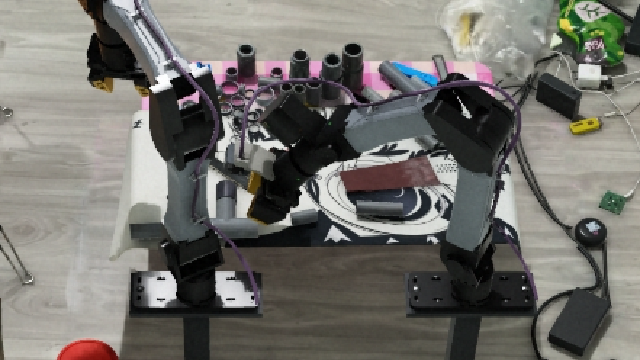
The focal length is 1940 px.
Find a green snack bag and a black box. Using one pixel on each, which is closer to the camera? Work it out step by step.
Green snack bag: pixel (585, 18), depth ≈ 388.5 cm
Black box: pixel (582, 312), depth ≈ 345.8 cm
Comparison: 345.8 < 388.5
Answer: black box
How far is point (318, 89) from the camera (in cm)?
333.1
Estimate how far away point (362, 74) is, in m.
3.37
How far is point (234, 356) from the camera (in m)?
3.40
